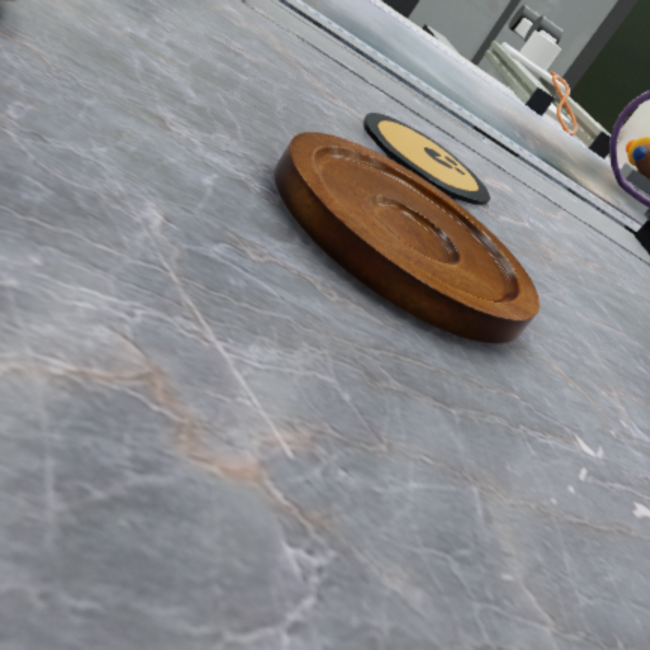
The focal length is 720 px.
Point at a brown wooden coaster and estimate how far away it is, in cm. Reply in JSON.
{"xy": [336, 193], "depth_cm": 24.6}
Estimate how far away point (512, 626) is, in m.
0.138
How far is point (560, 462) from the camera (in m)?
0.205
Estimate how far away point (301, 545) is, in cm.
12.4
